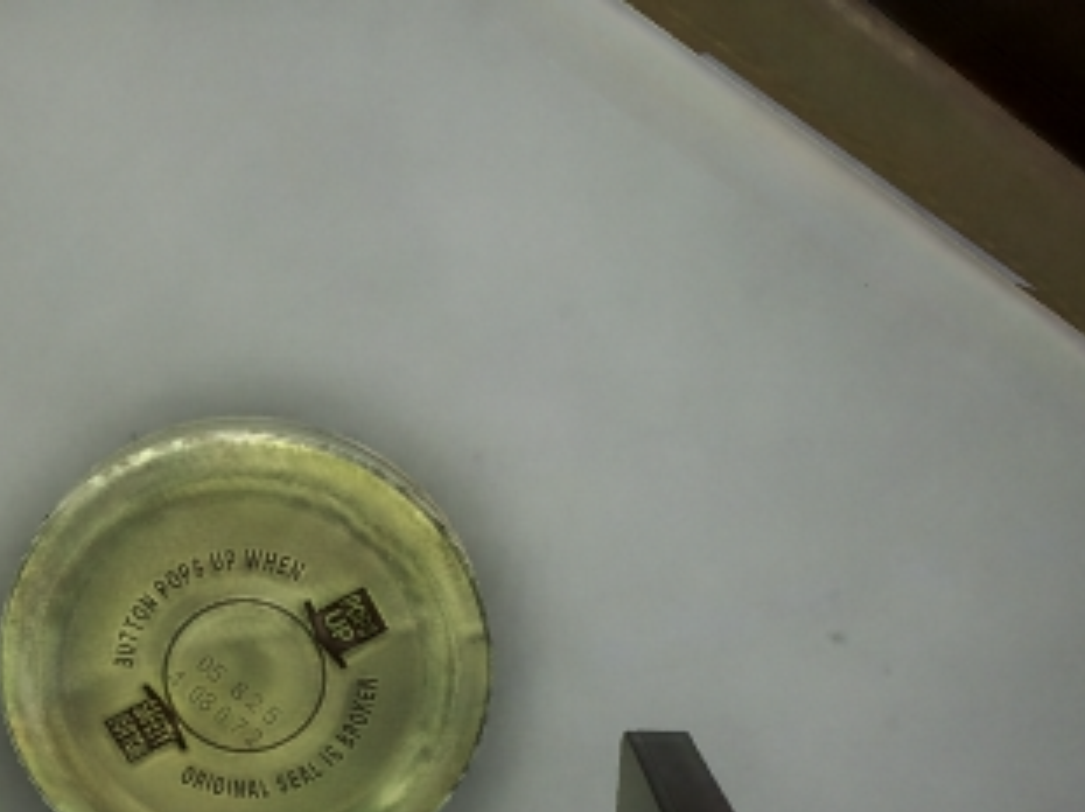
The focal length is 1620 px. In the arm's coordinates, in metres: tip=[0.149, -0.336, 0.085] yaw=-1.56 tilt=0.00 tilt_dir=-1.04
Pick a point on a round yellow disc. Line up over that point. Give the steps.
Round yellow disc: at (313, 733)
Where the gripper would land: (235, 669)
Error right in the picture ~ 0.010 m
Error up in the picture ~ -0.009 m
Picture right, in the arm's axes = (cos(yaw), sin(yaw)) = (cos(-1.56), sin(-1.56)) = (0.011, -1.000)
Picture up, in the arm's axes = (-sin(yaw), cos(yaw)) = (1.000, 0.011)
Move = error right * picture right + error up * picture up = 0.010 * (0.011, -1.000) + (-0.009) * (1.000, 0.011) = (-0.009, -0.010) m
New position = tip + move = (0.149, -0.336) + (-0.009, -0.010) = (0.140, -0.346) m
Distance to move = sqrt((-0.009)**2 + (-0.010)**2) = 0.013 m
Lined up before the move (within 0.02 m)? 0.013 < 0.02, so yes
